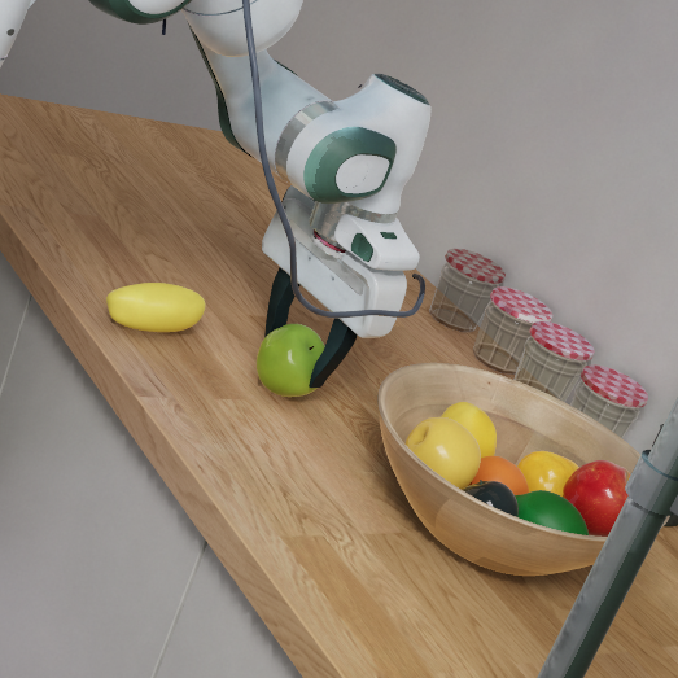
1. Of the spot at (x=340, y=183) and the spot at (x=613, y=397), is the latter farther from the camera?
yes
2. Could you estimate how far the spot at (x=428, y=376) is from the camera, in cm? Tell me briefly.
Somewhere near 157 centimetres.
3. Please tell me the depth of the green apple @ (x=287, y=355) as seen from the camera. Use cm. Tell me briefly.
The depth is 161 centimetres.
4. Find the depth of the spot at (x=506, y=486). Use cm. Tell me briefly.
Close to 143 centimetres.
